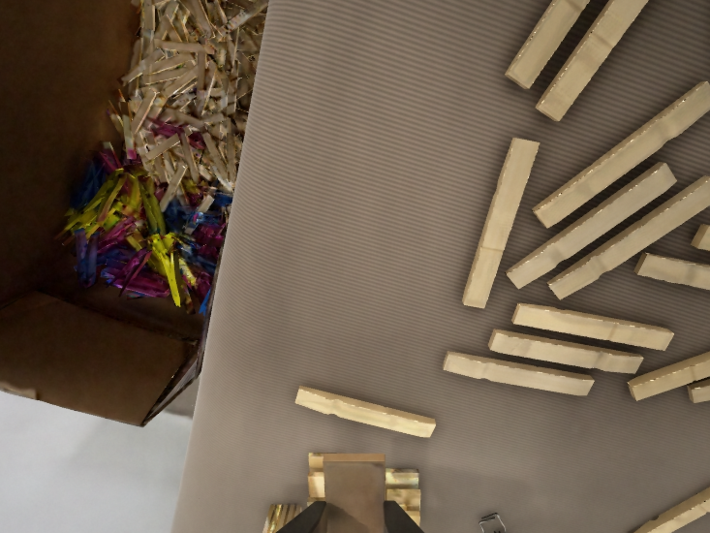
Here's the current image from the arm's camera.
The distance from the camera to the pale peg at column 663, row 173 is 122 millimetres.
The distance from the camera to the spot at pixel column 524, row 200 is 135 millimetres.
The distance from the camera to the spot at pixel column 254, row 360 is 183 millimetres.
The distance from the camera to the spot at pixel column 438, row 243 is 147 millimetres.
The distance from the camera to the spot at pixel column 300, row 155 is 136 millimetres.
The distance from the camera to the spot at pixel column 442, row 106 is 123 millimetres.
